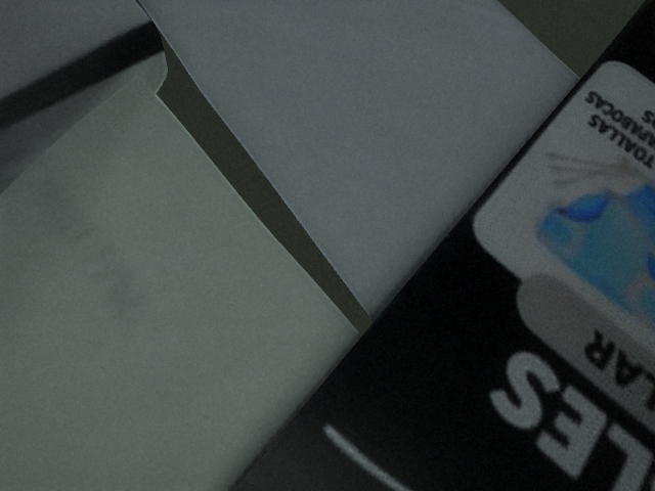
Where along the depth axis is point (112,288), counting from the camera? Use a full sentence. The range from the camera to point (112,288) is 11.0 cm.
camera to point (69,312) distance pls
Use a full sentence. Along the camera's viewing axis, point (69,312) is 10.3 cm out.
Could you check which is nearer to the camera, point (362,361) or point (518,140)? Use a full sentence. Of the two, point (362,361) and point (518,140), the one nearest the camera is point (362,361).
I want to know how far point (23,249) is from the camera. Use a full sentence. The camera is separated from point (23,249) by 10.7 cm.
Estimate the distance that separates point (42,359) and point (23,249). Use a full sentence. A string stretched from point (42,359) to point (23,249) would measure 2.8 cm.
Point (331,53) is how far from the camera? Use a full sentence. From the look of it, point (331,53) is 17.9 cm from the camera.
